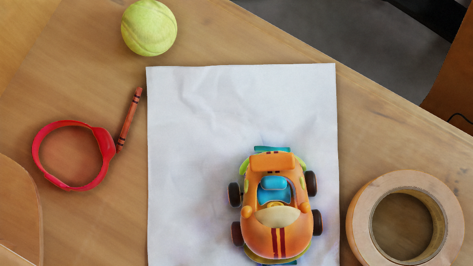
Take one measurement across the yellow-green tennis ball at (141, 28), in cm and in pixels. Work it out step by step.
Actual size ≈ 6.2 cm
Edge pixels: (121, 28), (177, 28)
Size in pixels = 177 - 121 = 56 px
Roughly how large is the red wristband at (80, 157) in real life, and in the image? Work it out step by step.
Actual size ≈ 9.0 cm
Edge pixels: (34, 137), (107, 169)
Size in pixels = √((107 - 34)² + (169 - 137)²) = 80 px
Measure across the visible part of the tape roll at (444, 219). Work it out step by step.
Actual size ≈ 12.1 cm
Edge pixels: (346, 217), (463, 217)
Size in pixels = 463 - 346 = 117 px
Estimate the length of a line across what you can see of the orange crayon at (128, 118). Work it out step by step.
Actual size ≈ 7.9 cm
Edge pixels: (117, 153), (140, 87)
Size in pixels = √((140 - 117)² + (153 - 87)²) = 70 px
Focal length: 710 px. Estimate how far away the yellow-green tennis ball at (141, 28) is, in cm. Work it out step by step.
Depth = focal length · actual size / size in pixels = 710 · 6.2 / 56 = 78.6 cm
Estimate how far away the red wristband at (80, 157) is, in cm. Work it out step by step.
Depth = focal length · actual size / size in pixels = 710 · 9.0 / 80 = 79.9 cm
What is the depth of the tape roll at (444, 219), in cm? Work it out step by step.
Depth = focal length · actual size / size in pixels = 710 · 12.1 / 117 = 73.4 cm
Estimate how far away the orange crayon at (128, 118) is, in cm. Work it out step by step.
Depth = focal length · actual size / size in pixels = 710 · 7.9 / 70 = 80.1 cm
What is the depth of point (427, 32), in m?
1.57
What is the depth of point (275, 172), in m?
0.75
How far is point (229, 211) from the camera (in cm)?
79.7
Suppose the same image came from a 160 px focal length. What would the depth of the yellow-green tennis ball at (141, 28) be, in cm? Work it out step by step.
Depth = focal length · actual size / size in pixels = 160 · 6.2 / 56 = 17.7 cm
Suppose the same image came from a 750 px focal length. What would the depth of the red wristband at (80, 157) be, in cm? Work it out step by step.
Depth = focal length · actual size / size in pixels = 750 · 9.0 / 80 = 84.4 cm
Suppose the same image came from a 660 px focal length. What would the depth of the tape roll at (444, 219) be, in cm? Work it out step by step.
Depth = focal length · actual size / size in pixels = 660 · 12.1 / 117 = 68.3 cm
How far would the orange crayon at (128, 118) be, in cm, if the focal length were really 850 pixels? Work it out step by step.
Depth = focal length · actual size / size in pixels = 850 · 7.9 / 70 = 95.9 cm
